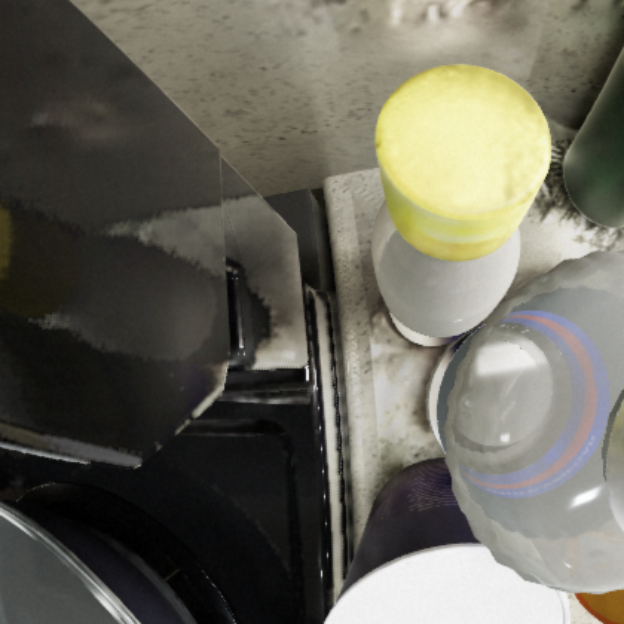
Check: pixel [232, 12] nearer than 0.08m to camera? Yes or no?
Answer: No.
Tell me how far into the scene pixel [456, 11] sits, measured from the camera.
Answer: Estimated at 0.137m.
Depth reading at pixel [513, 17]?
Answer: Approximately 0.139m.
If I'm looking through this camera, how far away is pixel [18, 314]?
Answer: It's roughly 0.047m from the lens.
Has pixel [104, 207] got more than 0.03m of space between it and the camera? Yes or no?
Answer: Yes.
